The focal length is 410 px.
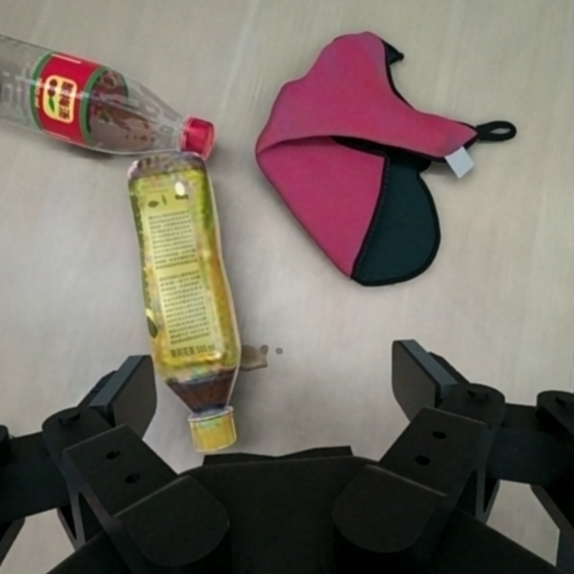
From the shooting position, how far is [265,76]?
14.07 inches

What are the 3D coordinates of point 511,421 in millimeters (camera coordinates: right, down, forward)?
(54, 32, 100)

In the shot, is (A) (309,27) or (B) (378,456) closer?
(B) (378,456)

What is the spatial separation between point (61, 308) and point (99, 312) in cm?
3.1

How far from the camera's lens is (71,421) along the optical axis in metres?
0.097

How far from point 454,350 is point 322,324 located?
0.109 m

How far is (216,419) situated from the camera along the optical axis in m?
0.278

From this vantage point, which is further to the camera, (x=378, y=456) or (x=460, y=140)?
(x=460, y=140)

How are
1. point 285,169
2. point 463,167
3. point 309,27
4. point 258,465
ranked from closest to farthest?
point 258,465
point 285,169
point 463,167
point 309,27

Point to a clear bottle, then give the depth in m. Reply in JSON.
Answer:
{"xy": [8, 91], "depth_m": 0.285}

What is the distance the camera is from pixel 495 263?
344 millimetres

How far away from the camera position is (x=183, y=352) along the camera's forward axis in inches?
10.54

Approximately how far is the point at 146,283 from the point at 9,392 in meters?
0.153

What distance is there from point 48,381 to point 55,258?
98mm

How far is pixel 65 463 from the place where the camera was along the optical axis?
3.20 inches

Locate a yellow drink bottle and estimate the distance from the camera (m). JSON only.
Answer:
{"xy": [179, 283], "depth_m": 0.274}

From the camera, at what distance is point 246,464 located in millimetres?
82

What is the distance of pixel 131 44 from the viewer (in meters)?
0.356

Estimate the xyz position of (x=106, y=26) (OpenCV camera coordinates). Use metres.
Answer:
(-0.164, -0.237, 0.357)

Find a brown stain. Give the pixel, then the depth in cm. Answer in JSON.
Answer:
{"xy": [259, 362], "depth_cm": 32.5}
